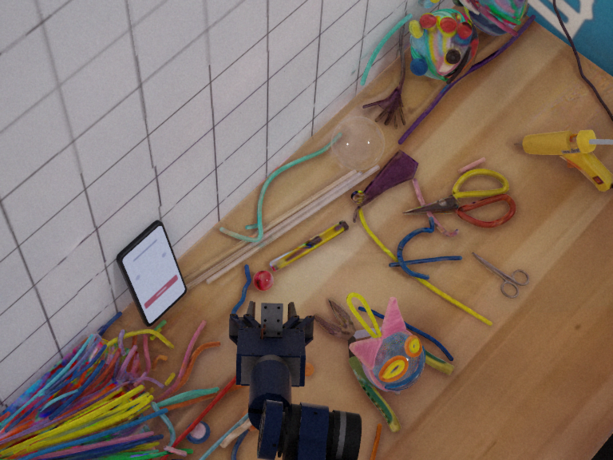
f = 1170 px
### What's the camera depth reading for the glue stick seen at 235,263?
1.66m.

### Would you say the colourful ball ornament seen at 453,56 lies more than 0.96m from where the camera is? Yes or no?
Yes.

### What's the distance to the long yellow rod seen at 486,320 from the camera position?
1.64m.

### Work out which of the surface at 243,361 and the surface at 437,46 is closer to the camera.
The surface at 243,361.

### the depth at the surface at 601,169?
1.72m.

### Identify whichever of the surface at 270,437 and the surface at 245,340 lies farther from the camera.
The surface at 245,340.

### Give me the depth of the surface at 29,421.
1.51m.

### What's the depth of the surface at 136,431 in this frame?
1.54m.

